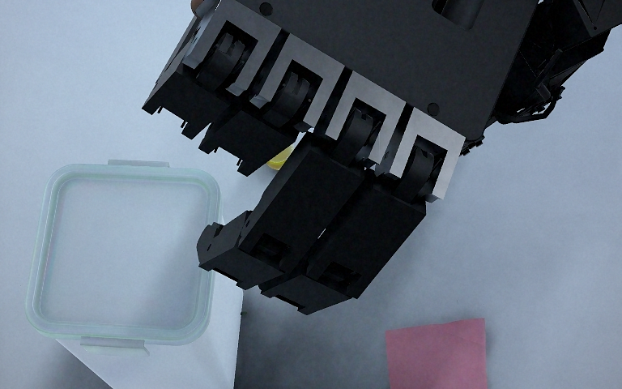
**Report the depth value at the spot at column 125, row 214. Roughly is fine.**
As far as I can tell, the spot at column 125, row 214 is 67 centimeters from the camera.

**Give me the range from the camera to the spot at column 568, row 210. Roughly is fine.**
The photo places the spot at column 568, row 210 at a depth of 84 centimeters.

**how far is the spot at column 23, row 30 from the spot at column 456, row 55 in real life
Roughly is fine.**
Taking depth into account, the spot at column 456, row 55 and the spot at column 23, row 30 are 53 centimeters apart.

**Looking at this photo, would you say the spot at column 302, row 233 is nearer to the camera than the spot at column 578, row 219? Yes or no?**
Yes

